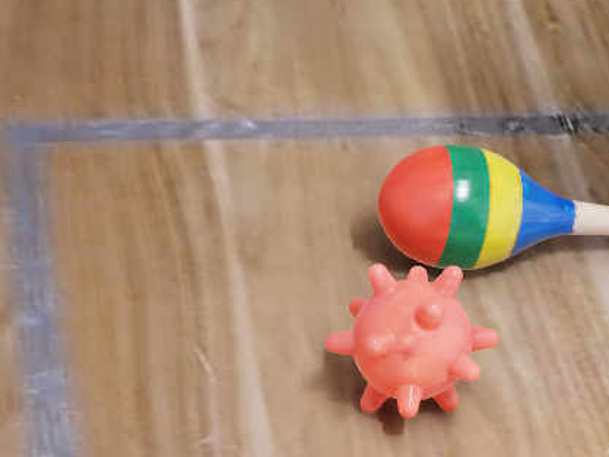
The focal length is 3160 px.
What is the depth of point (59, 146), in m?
1.510
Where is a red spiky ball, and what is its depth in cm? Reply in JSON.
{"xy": [405, 320], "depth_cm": 131.4}
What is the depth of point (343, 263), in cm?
144.2
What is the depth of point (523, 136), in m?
1.553
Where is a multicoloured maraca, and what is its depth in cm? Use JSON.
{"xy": [484, 218], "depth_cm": 141.2}
